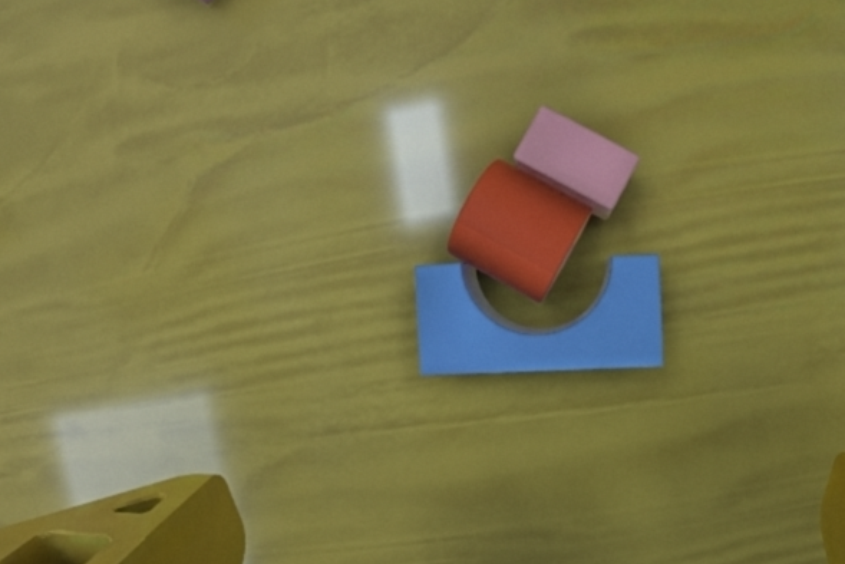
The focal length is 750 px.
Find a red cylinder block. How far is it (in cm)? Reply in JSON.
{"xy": [527, 243], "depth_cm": 18.2}
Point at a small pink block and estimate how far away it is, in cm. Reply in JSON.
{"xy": [601, 182], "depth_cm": 17.9}
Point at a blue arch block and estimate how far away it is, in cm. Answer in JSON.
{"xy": [461, 319], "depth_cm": 18.5}
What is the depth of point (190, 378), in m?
0.224
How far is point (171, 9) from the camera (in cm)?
21.5
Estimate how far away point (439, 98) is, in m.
0.210
